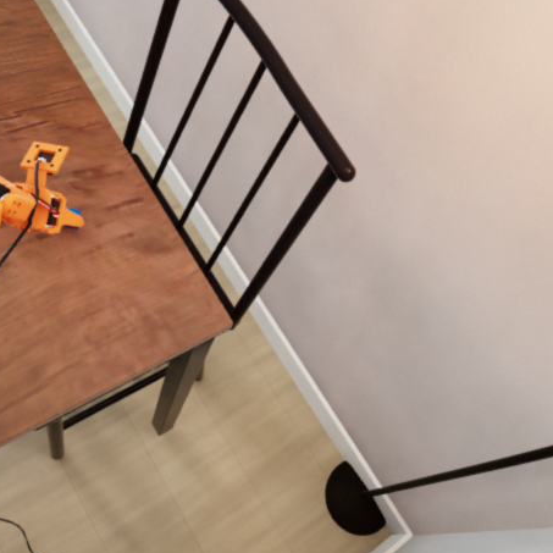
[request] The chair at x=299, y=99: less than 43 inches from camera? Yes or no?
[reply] Yes
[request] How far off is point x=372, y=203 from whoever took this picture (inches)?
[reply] Around 37.6 inches
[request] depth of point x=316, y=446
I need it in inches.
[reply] Around 57.8 inches
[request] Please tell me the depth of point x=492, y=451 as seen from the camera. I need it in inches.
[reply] Around 37.8 inches
